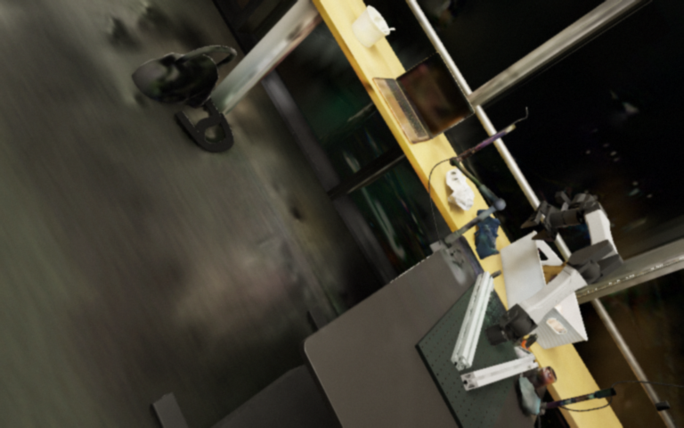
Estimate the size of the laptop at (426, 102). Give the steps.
Real size ≈ 29.9 cm
Opposite edges: (408, 70), (444, 131)
Apparent size = √((444 − 408)² + (131 − 70)²) = 71 px
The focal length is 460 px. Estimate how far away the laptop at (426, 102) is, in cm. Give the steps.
Distance from the camera = focal length × real size / apparent size = 460 × 29.9 / 71 = 193.7 cm
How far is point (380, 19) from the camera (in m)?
1.935
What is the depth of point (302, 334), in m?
1.954
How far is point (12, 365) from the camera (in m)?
1.175
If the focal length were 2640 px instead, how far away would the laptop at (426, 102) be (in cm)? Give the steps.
Distance from the camera = focal length × real size / apparent size = 2640 × 29.9 / 71 = 1111.8 cm
